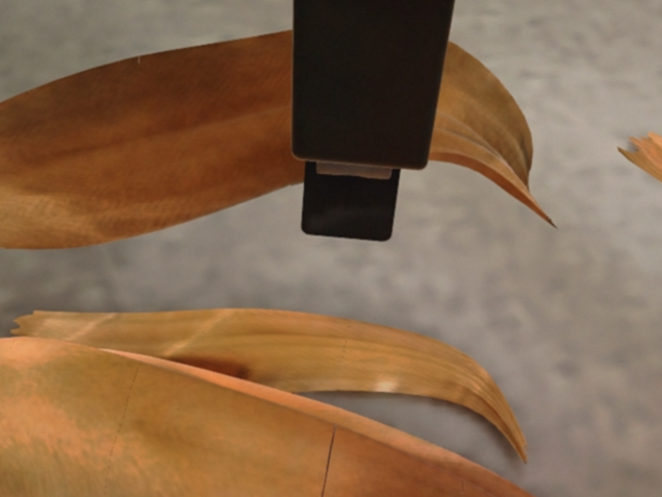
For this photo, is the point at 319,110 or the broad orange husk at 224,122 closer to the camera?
point at 319,110
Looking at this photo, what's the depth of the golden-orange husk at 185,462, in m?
0.367
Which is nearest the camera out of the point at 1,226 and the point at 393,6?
point at 393,6
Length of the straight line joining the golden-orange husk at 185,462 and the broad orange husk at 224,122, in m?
0.120
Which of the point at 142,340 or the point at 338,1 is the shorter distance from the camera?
point at 338,1
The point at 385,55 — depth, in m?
0.198
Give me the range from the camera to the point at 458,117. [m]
0.309
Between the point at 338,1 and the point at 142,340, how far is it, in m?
0.268
